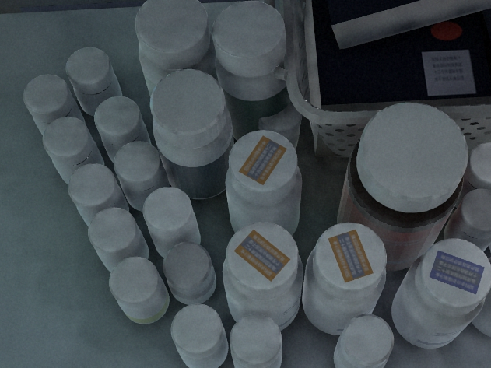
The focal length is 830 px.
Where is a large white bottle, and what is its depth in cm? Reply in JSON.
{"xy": [274, 198], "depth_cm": 47.1}
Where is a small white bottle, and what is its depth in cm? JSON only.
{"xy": [89, 68], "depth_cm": 54.0}
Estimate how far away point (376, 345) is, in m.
0.460
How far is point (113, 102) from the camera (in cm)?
52.6
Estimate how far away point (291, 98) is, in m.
0.487
